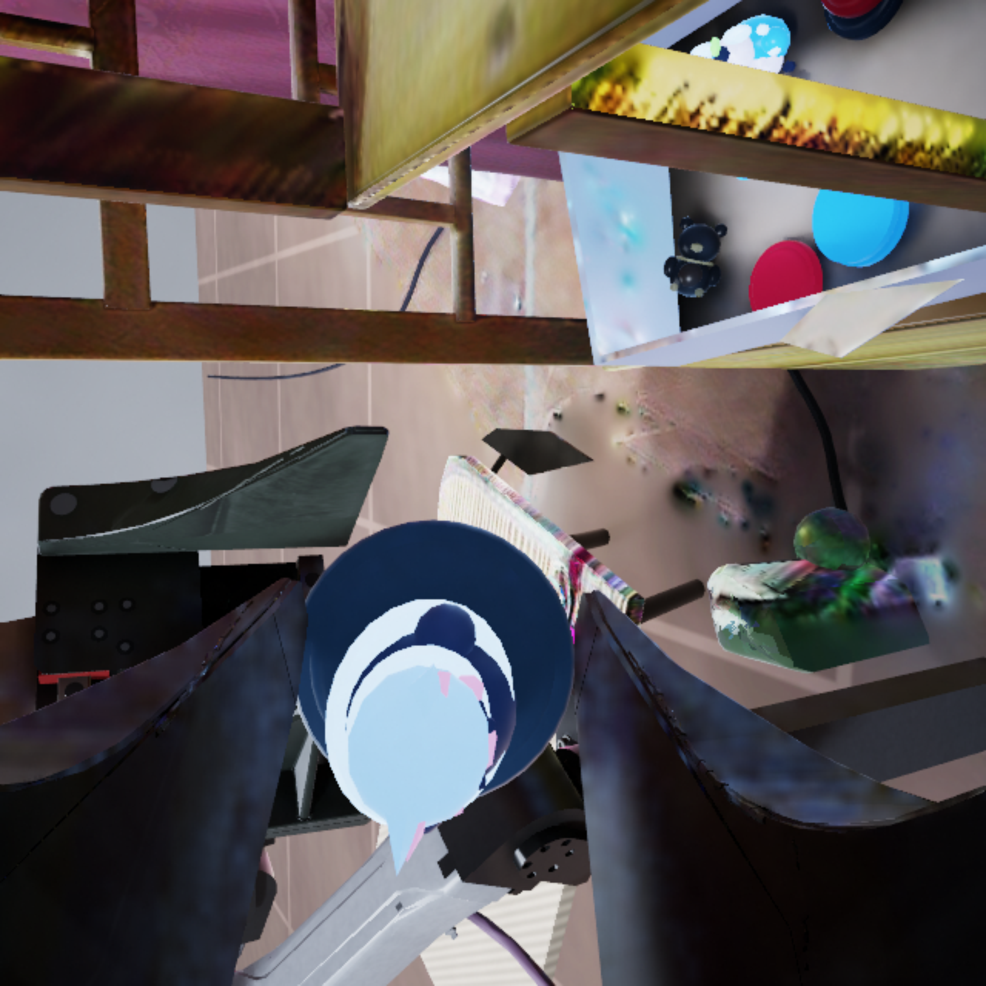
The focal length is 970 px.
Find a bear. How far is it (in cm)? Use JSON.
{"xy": [683, 271], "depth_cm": 52.6}
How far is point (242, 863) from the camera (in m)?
0.12
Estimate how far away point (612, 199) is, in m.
0.55
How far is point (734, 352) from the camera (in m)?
0.53
